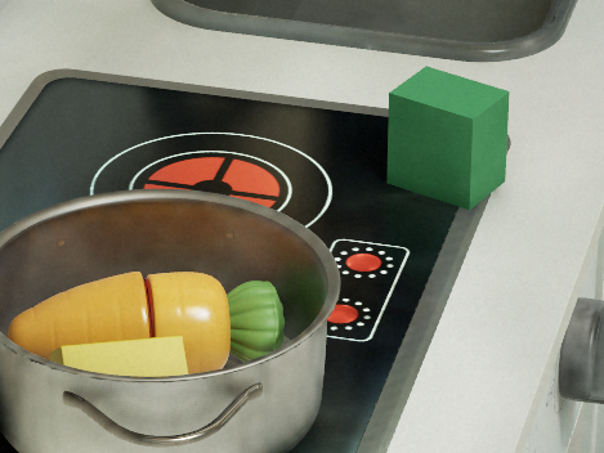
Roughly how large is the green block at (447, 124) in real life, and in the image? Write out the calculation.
Physical size ≈ 4.9 cm
Edge pixels: (444, 201), (450, 73)
Size in the image = √((450 - 444)² + (201 - 73)²) = 128 px
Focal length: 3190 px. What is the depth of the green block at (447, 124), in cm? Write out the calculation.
Depth = focal length × physical size / size in the image = 3190 × 4.9 / 128 = 122.1 cm
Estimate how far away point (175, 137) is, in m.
1.24
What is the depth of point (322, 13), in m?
1.48
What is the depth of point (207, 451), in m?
1.01
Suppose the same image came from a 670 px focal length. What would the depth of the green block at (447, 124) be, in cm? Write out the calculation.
Depth = focal length × physical size / size in the image = 670 × 4.9 / 128 = 25.6 cm
